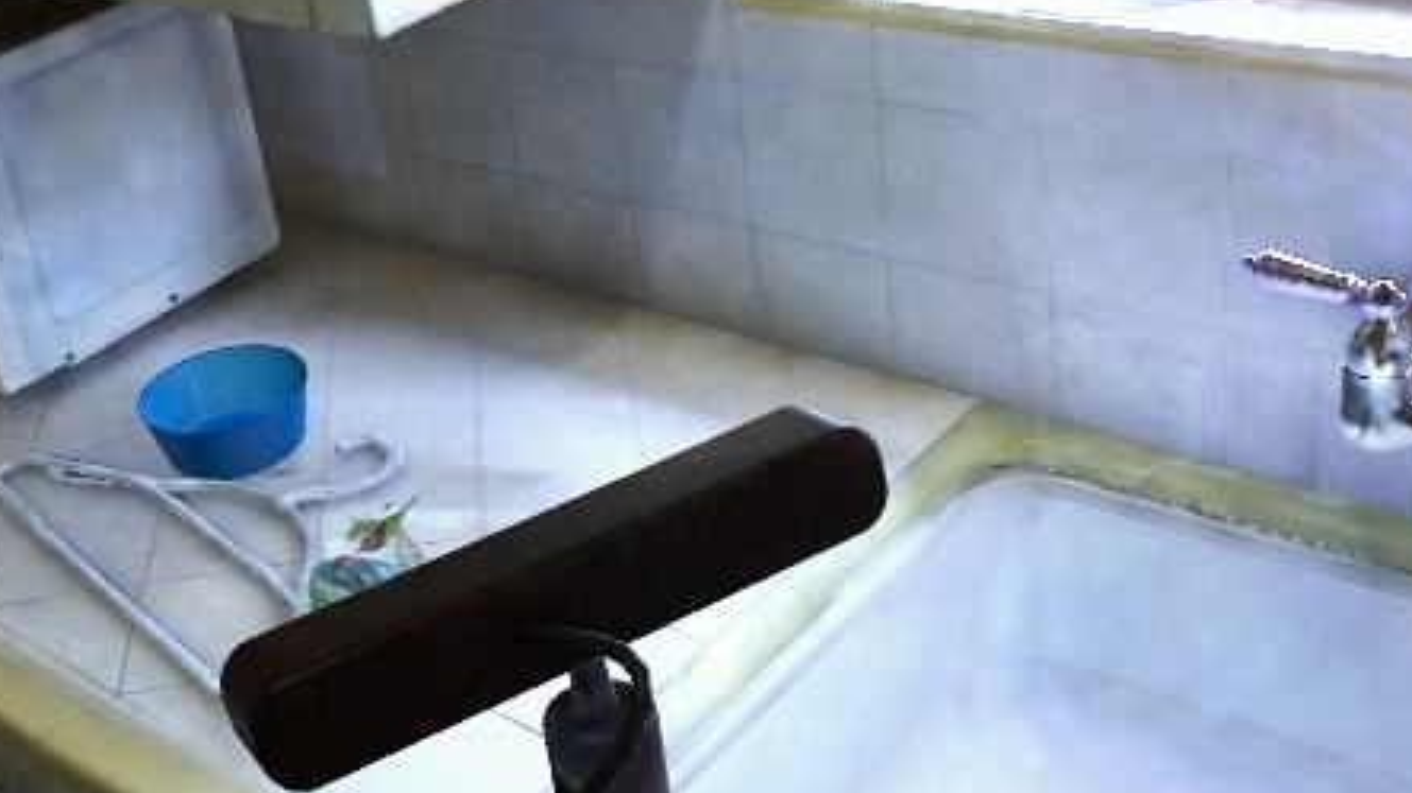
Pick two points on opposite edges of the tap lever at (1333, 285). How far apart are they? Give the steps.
Actual size ≈ 8.3 cm
Opposite edges: (1243, 262), (1408, 304)
Size in the image = √((1408 - 1243)² + (304 - 262)²) = 170 px
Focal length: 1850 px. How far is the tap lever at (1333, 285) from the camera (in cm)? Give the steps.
Distance from the camera = focal length · actual size / size in the image = 1850 · 8.3 / 170 = 90.3 cm
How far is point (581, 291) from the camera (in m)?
1.417
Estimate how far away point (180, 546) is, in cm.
119.3
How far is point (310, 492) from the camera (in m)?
1.209
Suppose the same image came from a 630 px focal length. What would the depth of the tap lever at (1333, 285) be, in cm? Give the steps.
Distance from the camera = focal length · actual size / size in the image = 630 · 8.3 / 170 = 30.8 cm
